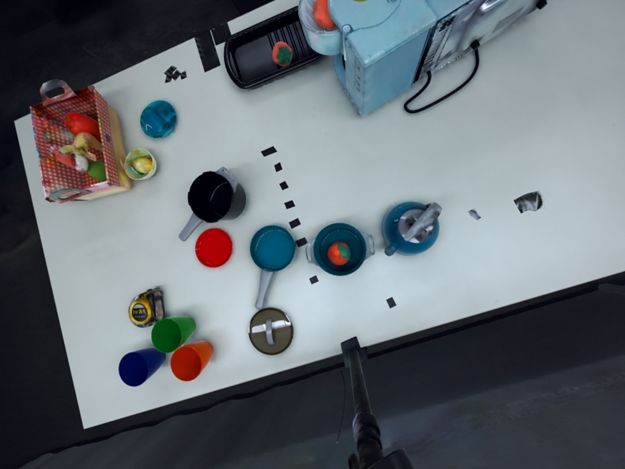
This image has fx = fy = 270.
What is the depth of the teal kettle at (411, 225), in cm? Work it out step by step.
Physical span ≈ 12.0 cm
Edges: (411, 201), (411, 255)
Apparent span = 255 - 201 = 54 px
Distance from the camera = focal length * physical span / apparent span = 270 * 12.0 / 54 = 60.0 cm
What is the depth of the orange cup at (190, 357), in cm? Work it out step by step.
Physical span ≈ 7.7 cm
Edges: (180, 347), (203, 370)
Apparent span = sqrt((203 - 180)^2 + (370 - 347)^2) = 33 px
Distance from the camera = focal length * physical span / apparent span = 270 * 7.7 / 33 = 63.0 cm
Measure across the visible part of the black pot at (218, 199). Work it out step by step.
Physical span ≈ 11.2 cm
Edges: (196, 178), (215, 222)
Apparent span = sqrt((215 - 196)^2 + (222 - 178)^2) = 48 px
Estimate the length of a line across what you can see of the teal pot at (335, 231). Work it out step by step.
Physical span ≈ 11.5 cm
Edges: (322, 229), (358, 269)
Apparent span = sqrt((358 - 322)^2 + (269 - 229)^2) = 54 px
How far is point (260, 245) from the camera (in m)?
0.683
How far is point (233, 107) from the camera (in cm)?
71.9
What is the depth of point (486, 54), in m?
0.636
